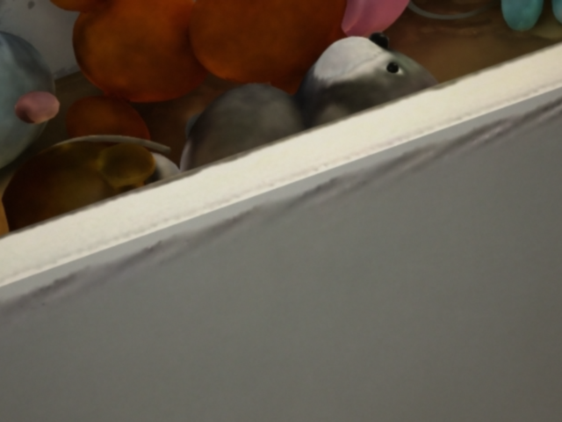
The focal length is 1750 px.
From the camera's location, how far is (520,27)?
18.33 inches

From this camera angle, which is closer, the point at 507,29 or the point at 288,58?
the point at 288,58

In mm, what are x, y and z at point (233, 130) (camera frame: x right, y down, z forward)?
(-10, -18, 381)

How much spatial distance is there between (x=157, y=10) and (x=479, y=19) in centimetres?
9.4

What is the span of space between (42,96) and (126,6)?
0.064 meters

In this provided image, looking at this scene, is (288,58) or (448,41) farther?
(448,41)

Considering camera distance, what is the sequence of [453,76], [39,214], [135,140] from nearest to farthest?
[39,214] < [135,140] < [453,76]

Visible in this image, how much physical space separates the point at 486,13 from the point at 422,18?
18mm

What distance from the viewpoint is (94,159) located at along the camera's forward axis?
38.3 centimetres

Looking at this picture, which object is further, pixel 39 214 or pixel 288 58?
pixel 288 58

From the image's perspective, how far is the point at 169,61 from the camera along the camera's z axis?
1.423ft

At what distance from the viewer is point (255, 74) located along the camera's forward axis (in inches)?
16.65

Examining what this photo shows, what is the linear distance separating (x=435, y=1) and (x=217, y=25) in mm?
90

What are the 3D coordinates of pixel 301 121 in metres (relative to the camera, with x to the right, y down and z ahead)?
(0.005, -0.020, 0.391)

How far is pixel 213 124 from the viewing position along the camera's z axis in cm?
38.4

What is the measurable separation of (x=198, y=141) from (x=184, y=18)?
0.062m

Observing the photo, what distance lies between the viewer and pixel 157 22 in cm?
43.4

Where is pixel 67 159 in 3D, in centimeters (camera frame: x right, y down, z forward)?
(-4.7, -1.1, 38.2)

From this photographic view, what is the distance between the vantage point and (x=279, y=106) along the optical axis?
1.277 feet

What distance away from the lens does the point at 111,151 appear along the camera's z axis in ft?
1.257

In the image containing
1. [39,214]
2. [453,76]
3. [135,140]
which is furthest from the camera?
[453,76]

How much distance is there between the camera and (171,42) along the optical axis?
0.433 meters
